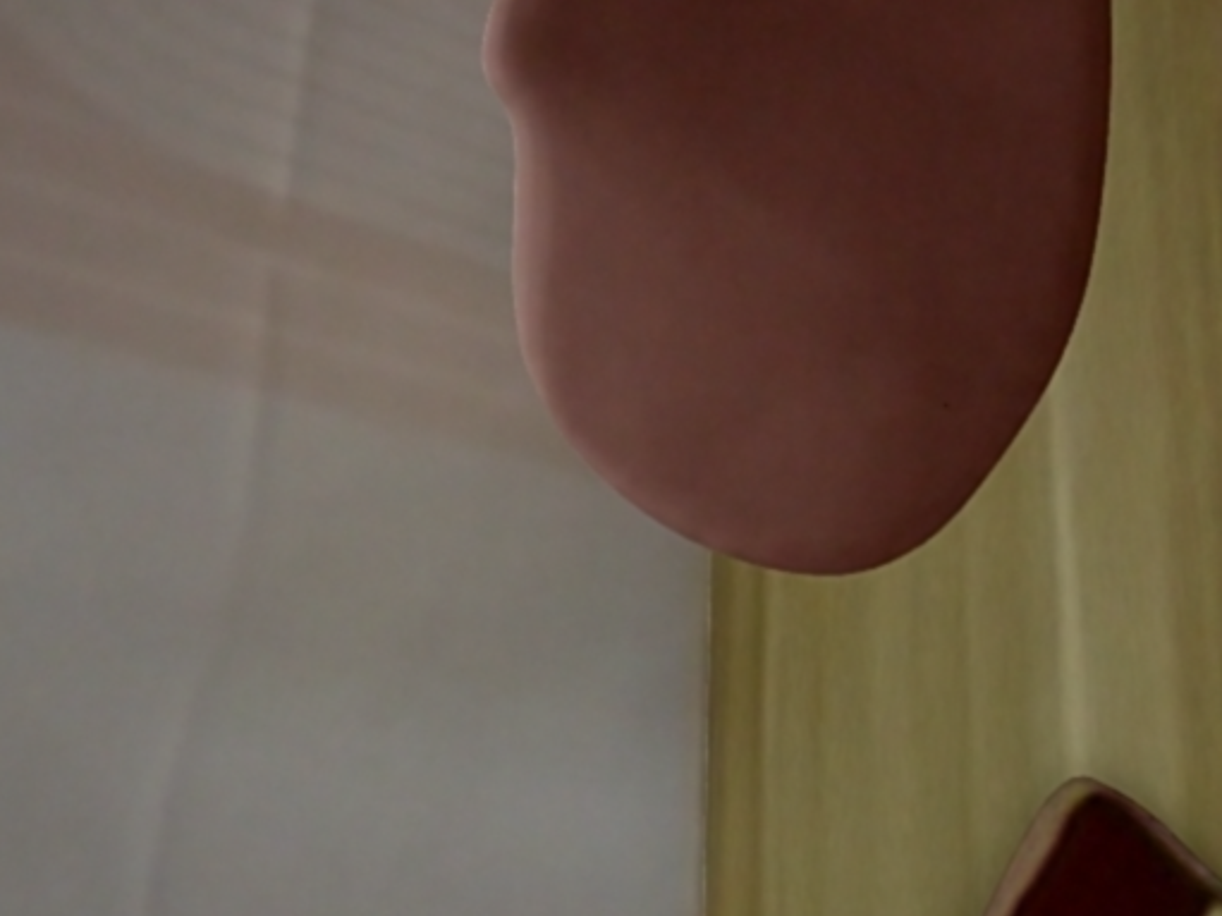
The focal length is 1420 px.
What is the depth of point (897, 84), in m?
0.132
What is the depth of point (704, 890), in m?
0.379
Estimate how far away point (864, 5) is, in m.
0.131
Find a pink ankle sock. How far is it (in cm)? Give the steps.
Location: (795, 316)
Edge pixels: (492, 88), (1111, 93)
Apparent span = sqrt((1111 - 492)**2 + (93 - 88)**2) = 619 px
Physical span ~ 6.0 cm
Distance = focal length * physical span / apparent span = 1420 * 6.0 / 619 = 13.8 cm
